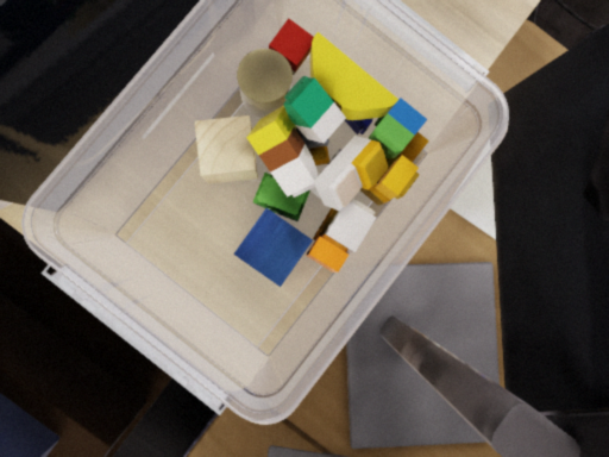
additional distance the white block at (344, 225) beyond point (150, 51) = 6.5 centimetres
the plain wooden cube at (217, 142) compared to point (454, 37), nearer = the plain wooden cube at (217, 142)
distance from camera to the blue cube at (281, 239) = 45.1 centimetres
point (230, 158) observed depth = 45.3 centimetres
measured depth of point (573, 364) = 34.6 centimetres
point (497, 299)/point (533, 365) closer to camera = point (533, 365)
